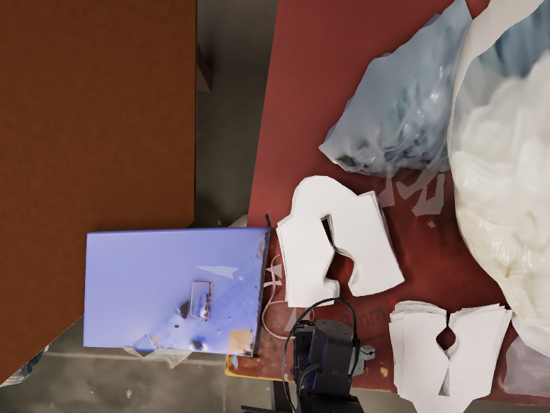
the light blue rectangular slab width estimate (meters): 0.270
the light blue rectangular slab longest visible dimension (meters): 0.383
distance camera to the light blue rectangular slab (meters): 0.706
